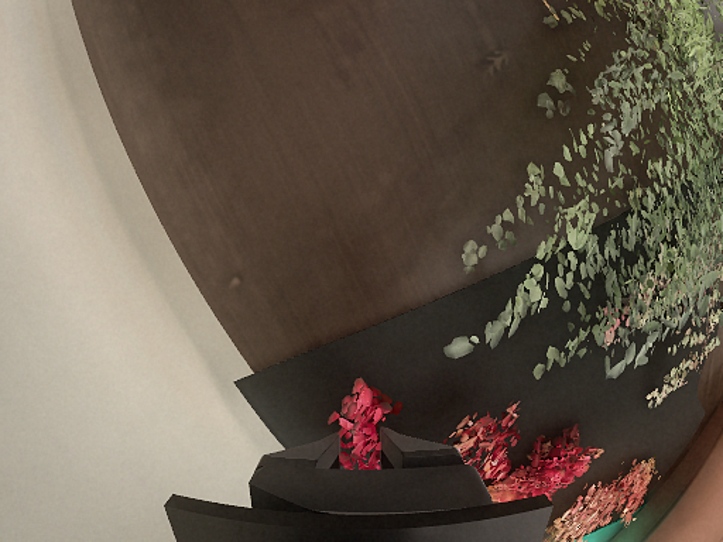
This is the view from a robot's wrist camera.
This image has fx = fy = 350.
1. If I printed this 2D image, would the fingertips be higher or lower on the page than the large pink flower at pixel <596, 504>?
In the 2D image, the fingertips appear higher than the large pink flower at pixel <596, 504>.
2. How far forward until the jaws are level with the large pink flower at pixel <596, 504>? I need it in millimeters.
Around 40 mm to go.
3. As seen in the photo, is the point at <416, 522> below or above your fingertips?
The point at <416, 522> appears below the fingertips in the photo.
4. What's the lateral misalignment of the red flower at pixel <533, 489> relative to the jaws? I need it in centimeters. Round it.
Just about 12 cm right.
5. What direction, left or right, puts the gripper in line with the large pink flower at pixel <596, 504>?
Easy: right.
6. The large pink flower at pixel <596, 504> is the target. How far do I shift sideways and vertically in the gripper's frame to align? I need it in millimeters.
Shift 211 mm right and 121 mm down.
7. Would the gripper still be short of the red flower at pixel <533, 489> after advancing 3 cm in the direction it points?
No.
